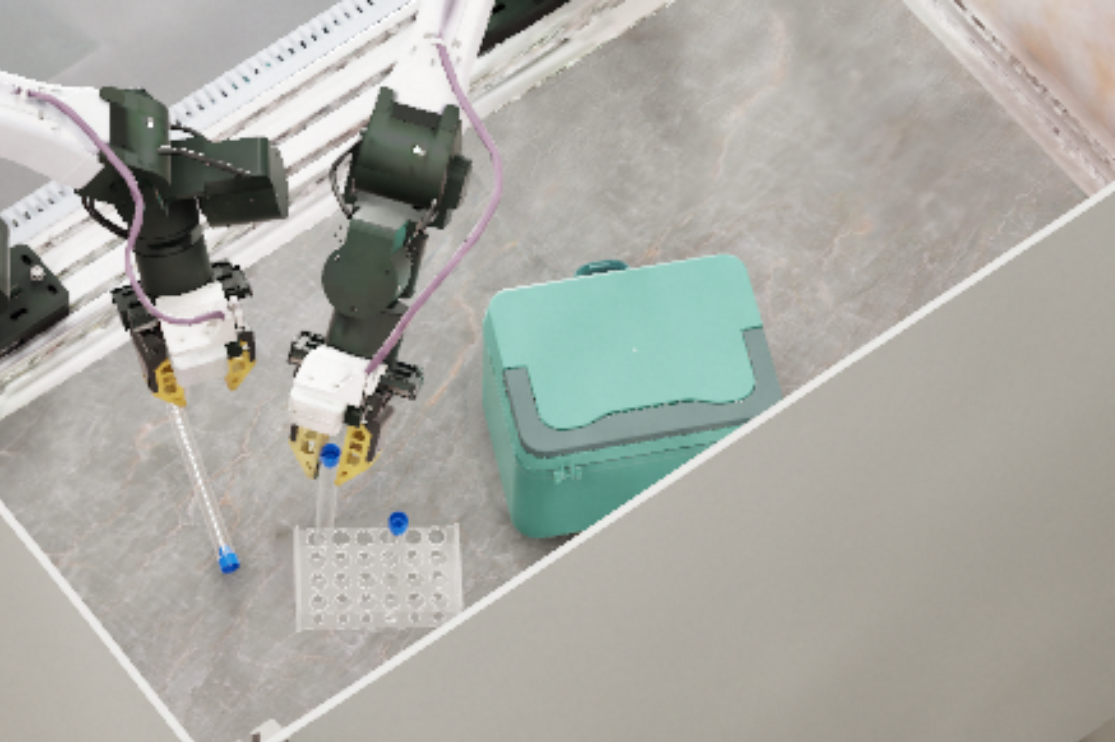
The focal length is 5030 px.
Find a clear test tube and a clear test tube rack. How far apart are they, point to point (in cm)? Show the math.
Clear test tube: at (220, 529), depth ≈ 399.6 cm
Clear test tube rack: at (424, 580), depth ≈ 395.5 cm
Difference in the image plane ≈ 16.6 cm
Depth difference = 399.6 - 395.5 = 4.1 cm
Total distance = √(difference in the image plane² + depth difference²) = √(16.6² + 4.1²) = 17.1 cm
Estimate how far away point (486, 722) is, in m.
3.085
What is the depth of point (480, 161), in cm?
418.0
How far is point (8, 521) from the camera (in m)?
2.958
